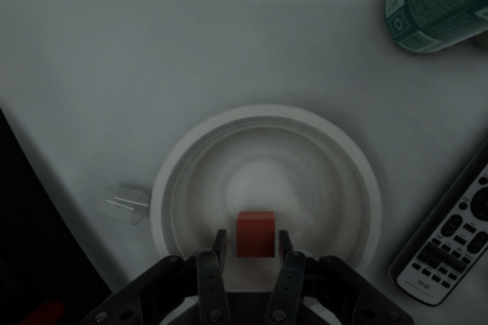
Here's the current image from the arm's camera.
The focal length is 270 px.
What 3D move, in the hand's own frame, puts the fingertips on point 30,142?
19.3 cm to the left, 7.4 cm up, 3.5 cm forward

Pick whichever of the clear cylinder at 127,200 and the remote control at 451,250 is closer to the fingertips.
clear cylinder

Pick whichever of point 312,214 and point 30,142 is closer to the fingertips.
point 312,214

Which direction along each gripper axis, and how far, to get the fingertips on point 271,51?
1.4 cm to the right, 14.8 cm up, 3.4 cm forward

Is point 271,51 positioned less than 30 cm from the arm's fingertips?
yes

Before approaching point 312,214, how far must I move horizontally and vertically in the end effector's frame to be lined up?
5.0 cm to the right, 1.2 cm up

